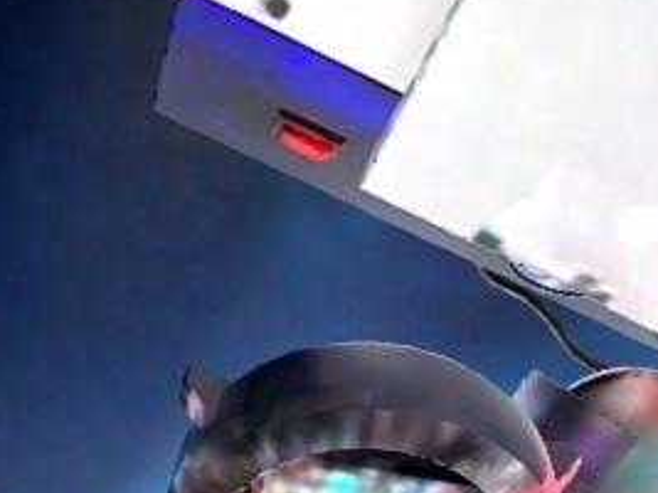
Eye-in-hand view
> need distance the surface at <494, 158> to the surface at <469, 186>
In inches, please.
About 0.4 inches apart.
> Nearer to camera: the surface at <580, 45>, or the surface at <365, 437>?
the surface at <365, 437>
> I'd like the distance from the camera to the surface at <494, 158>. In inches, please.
About 7.5 inches.
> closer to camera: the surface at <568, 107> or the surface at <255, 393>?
The surface at <255, 393>, I think.
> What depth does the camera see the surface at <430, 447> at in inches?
About 3.2 inches.
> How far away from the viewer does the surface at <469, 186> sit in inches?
Estimated at 7.6 inches.
